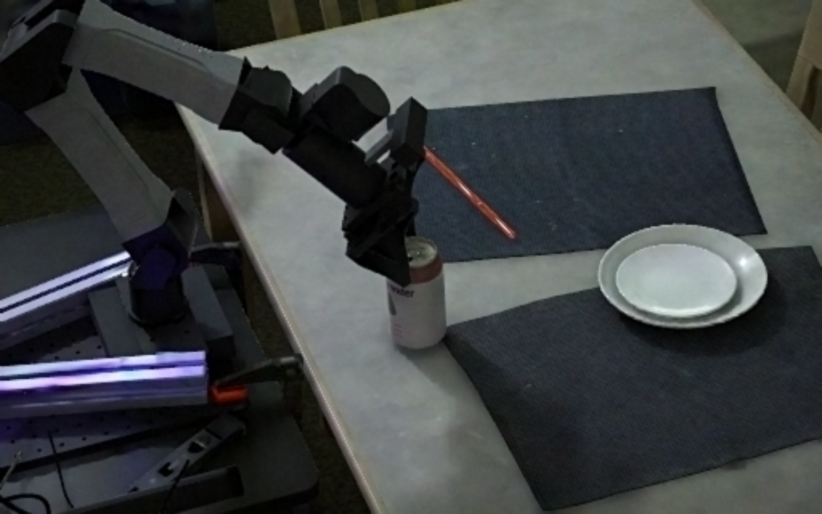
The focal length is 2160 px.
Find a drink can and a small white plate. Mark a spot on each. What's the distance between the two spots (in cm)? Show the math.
Drink can: at (421, 322), depth ≈ 243.3 cm
Small white plate: at (694, 278), depth ≈ 252.7 cm
Gap across the image ≈ 32.4 cm
Depth gap = 252.7 − 243.3 = 9.4 cm
Distance = √(gap across the image² + depth gap²) = √(32.4² + 9.4²) = 33.7 cm
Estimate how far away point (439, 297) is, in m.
2.428
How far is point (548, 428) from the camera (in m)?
2.347
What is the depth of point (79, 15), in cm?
228.1
